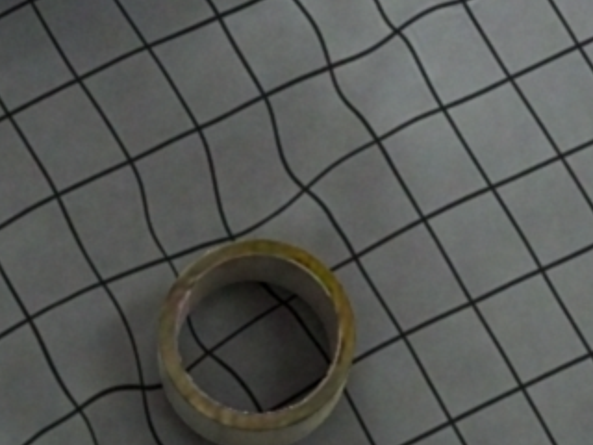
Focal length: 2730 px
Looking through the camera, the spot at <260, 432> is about 4.1 feet away.
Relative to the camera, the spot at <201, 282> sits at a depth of 4.1 feet.
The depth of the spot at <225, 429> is 4.1 feet.
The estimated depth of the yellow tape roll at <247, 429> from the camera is 4.1 feet.
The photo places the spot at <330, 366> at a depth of 4.3 feet.
